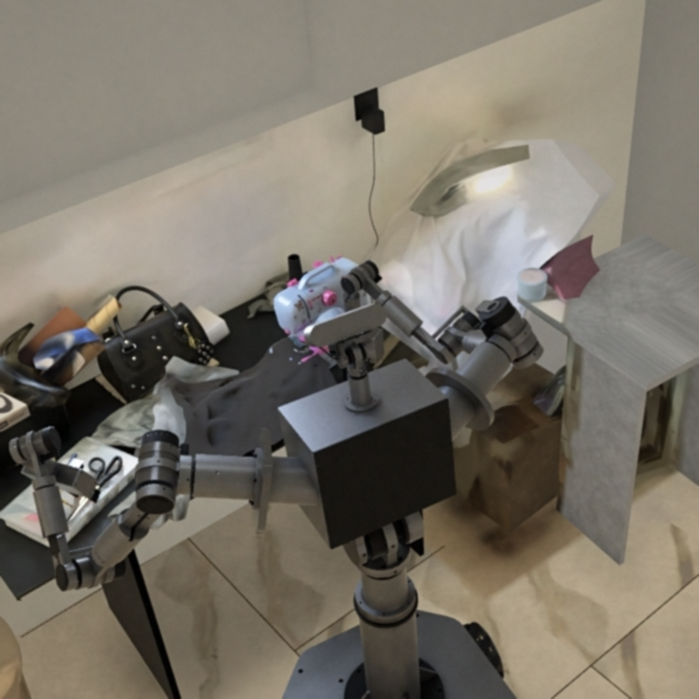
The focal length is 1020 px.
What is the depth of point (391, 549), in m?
2.12
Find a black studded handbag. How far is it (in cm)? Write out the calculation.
Location: (136, 352)
Endpoints: (97, 360), (192, 313)
Apparent size = √((192 − 97)² + (360 − 313)²) = 106 px
True size ≈ 28.5 cm
Distance from the camera = focal length × true size / apparent size = 1020 × 28.5 / 106 = 274.2 cm
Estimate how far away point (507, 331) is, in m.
2.14
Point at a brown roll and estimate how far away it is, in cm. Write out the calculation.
Location: (65, 372)
Endpoints: (50, 382), (95, 340)
Apparent size = √((95 − 50)² + (382 − 340)²) = 62 px
True size ≈ 15.0 cm
Distance from the camera = focal length × true size / apparent size = 1020 × 15.0 / 62 = 246.8 cm
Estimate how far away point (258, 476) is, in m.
1.91
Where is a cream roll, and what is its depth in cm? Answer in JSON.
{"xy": [101, 318], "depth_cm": 263.9}
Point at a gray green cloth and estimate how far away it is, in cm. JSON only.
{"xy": [128, 418], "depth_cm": 260.7}
